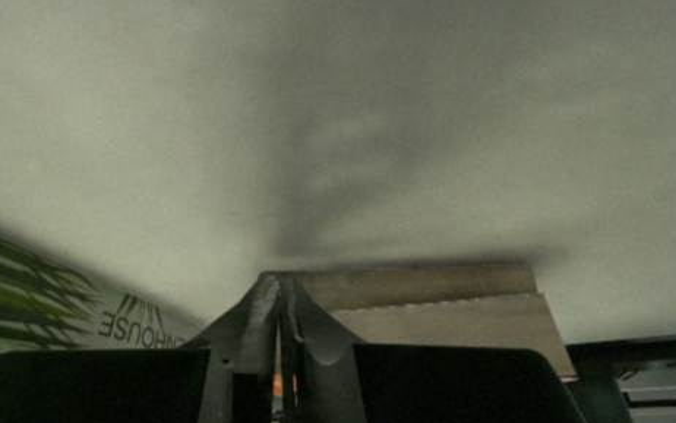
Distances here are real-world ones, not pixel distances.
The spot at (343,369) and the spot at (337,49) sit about 2.5 inches from each other.
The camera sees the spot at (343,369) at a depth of 1.6 inches.
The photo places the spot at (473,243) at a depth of 6.4 inches.
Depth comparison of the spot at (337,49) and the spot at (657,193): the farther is the spot at (657,193).
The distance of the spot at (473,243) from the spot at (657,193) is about 2.3 inches.
